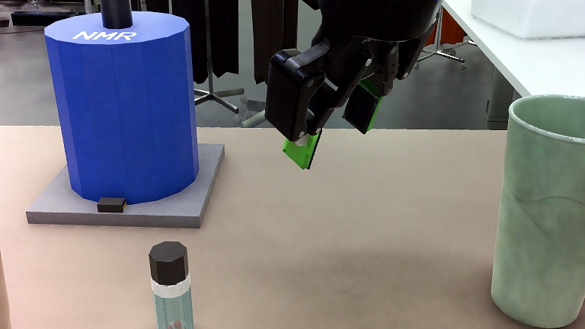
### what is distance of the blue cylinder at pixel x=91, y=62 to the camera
52.9 cm.

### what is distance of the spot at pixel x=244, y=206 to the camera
62.0 cm.

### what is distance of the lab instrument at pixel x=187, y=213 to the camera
57.8 cm.

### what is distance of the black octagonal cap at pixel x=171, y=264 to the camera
40.3 cm.

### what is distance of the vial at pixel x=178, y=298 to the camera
41.7 cm.

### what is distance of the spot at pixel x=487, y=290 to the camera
49.9 cm.

